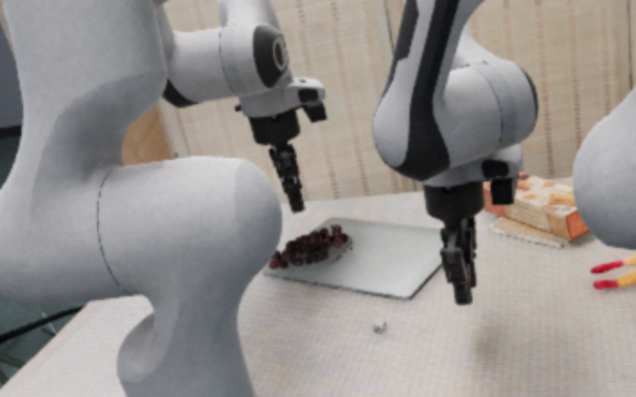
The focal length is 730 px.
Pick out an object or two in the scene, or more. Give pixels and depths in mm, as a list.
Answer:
- dark red grapes [317,245]: 1241 mm

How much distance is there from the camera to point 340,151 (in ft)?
5.131

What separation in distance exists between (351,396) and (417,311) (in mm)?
194

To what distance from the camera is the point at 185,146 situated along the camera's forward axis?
1.598 metres

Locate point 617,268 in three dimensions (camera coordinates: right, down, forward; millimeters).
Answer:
(444, 104, 1045)

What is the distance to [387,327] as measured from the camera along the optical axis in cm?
104.1

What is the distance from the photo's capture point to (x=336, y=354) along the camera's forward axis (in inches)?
39.97

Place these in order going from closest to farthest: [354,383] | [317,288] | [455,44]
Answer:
1. [455,44]
2. [354,383]
3. [317,288]

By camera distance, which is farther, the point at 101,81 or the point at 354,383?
the point at 354,383

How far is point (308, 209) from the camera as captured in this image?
4.925 ft

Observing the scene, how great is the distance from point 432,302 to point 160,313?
549 mm

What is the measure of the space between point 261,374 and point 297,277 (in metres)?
0.242

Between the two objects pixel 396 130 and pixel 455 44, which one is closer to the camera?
pixel 455 44

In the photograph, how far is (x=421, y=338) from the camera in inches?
39.46

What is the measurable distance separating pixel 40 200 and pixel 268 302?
0.626 m

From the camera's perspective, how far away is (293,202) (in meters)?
1.176

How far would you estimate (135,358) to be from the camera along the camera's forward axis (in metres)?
0.655

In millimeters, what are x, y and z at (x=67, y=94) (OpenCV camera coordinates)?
(-185, -77, 582)
